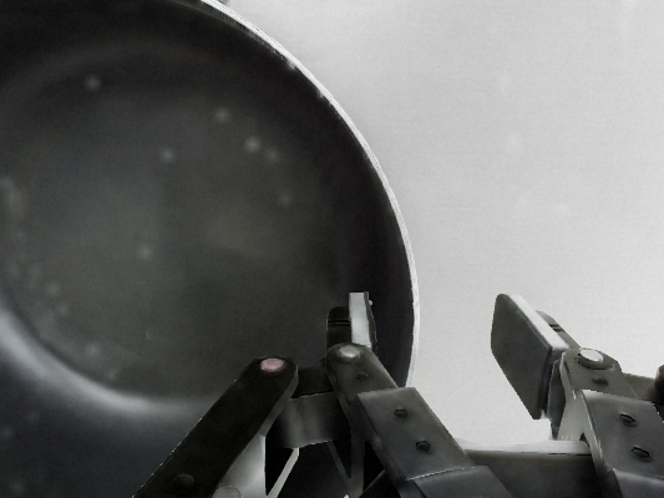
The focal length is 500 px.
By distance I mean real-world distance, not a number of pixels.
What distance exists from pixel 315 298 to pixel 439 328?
0.239 ft

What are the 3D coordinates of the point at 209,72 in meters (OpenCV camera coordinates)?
(-0.060, -0.086, 0.243)

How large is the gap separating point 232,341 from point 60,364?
0.10 metres

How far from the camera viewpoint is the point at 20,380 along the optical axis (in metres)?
0.28

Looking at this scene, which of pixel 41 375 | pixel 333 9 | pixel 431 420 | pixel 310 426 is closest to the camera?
pixel 431 420

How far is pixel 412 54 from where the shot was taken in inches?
9.66

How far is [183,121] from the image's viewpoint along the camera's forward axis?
0.819 feet

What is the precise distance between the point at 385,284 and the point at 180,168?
0.395 feet

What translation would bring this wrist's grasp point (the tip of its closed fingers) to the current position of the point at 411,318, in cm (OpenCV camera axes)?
(-0.4, 0.2, 0.7)

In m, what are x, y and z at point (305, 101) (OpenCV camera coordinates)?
(-0.012, -0.069, 0.235)

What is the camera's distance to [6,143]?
0.25 m

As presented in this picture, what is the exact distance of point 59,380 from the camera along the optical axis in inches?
11.31

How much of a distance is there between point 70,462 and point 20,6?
221mm

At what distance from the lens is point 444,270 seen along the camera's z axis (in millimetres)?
279

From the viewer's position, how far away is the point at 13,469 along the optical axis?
0.795 feet

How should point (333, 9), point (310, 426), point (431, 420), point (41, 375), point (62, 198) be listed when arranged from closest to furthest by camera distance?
point (431, 420), point (310, 426), point (333, 9), point (62, 198), point (41, 375)

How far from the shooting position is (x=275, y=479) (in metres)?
0.11

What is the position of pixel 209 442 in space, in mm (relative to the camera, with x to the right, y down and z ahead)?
(-22, 35, 90)

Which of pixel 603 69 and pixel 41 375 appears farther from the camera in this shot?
pixel 41 375

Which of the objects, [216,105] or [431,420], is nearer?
[431,420]

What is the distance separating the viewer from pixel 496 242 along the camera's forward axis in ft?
0.90

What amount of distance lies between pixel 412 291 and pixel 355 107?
12.0 centimetres

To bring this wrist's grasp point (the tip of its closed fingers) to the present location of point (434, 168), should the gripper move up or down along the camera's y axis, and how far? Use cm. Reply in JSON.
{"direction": "up", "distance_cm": 6.4}

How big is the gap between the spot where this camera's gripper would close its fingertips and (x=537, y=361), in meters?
0.04

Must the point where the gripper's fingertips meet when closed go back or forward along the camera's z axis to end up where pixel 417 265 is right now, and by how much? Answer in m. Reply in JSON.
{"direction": "forward", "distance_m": 0.110}

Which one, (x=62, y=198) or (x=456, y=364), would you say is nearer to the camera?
(x=62, y=198)

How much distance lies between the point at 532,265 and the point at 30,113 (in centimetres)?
27.4
